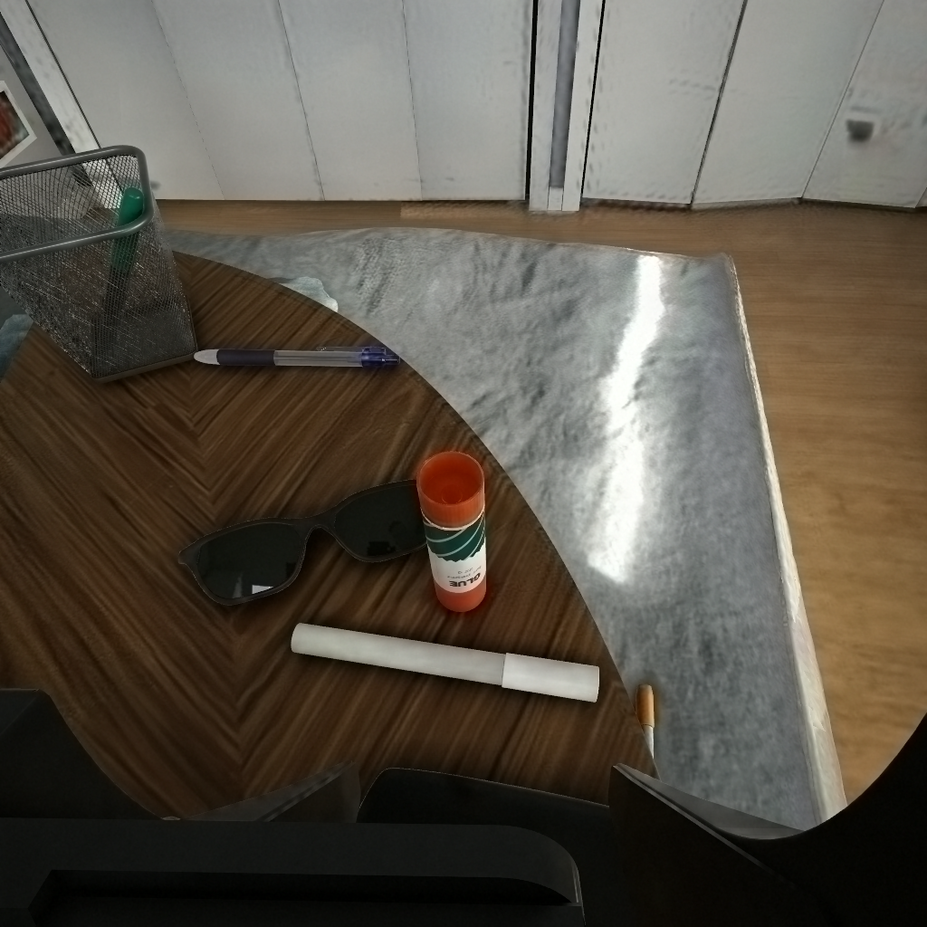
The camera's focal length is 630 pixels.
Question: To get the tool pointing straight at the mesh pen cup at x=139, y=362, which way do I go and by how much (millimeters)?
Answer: Left by 229 mm, up by 17 mm.

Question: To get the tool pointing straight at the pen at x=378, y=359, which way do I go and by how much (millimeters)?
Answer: Left by 69 mm, up by 19 mm.

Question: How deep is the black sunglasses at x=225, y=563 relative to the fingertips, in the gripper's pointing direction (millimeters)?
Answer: 162 mm.

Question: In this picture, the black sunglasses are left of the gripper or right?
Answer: Left.

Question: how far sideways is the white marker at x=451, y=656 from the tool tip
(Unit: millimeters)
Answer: Left by 14 mm.

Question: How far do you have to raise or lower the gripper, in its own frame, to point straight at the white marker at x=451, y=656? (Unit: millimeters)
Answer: Down by 75 mm.

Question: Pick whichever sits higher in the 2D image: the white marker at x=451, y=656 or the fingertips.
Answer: The white marker at x=451, y=656.

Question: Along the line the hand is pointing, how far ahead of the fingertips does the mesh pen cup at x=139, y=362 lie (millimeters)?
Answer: 299 mm.

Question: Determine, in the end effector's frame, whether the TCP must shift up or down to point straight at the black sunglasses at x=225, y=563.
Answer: Down.

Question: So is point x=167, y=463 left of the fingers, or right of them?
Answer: Left.

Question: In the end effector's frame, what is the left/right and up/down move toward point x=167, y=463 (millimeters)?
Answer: Left by 192 mm, down by 30 mm.

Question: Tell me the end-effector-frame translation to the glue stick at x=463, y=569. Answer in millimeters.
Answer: Left by 8 mm, down by 31 mm, forward by 132 mm.

